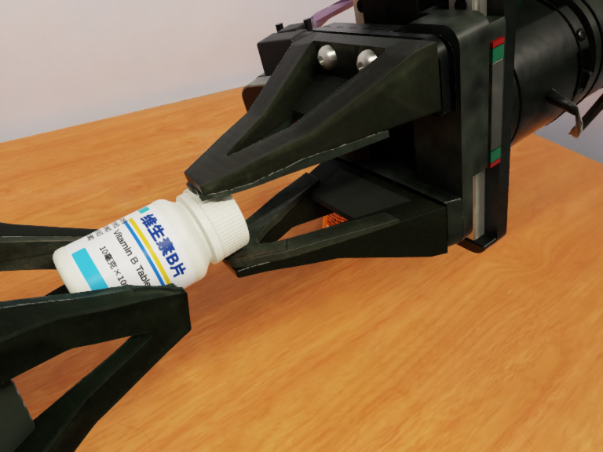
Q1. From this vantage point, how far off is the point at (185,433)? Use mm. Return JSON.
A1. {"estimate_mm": 276}

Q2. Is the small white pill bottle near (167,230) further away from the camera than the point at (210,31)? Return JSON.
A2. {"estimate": false}

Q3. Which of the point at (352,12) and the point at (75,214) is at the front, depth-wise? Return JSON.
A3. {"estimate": "point at (75,214)"}

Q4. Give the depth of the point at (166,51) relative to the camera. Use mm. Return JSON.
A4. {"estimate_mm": 620}

